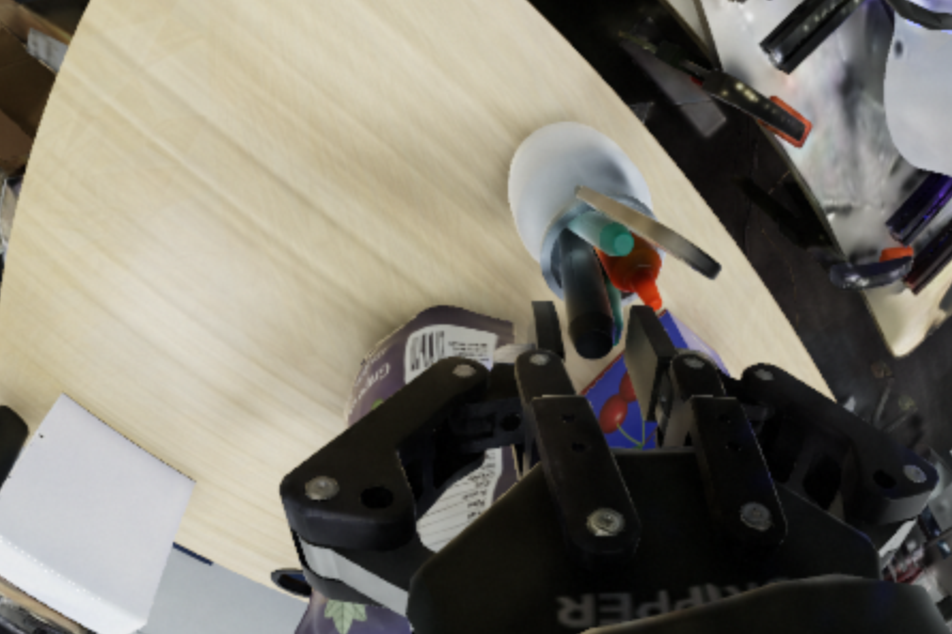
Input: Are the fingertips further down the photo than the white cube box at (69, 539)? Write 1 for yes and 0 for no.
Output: 0
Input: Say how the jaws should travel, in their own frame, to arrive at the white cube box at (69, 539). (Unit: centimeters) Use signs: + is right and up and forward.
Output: -38.5, -22.7, 2.7
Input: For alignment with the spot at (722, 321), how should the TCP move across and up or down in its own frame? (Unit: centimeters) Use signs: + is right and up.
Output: 12.9, -7.4
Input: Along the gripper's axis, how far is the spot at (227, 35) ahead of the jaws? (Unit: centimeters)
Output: 10.4
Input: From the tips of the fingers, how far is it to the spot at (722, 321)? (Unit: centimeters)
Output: 22.2
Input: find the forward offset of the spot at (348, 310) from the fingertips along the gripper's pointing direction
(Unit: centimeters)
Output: 14.2
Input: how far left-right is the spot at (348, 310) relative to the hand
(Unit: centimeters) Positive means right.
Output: -13.0
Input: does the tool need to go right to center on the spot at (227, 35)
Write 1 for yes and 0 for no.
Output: 0
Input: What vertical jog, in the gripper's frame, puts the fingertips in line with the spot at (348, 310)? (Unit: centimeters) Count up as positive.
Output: -6.0
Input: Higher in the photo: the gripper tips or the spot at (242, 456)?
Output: the gripper tips
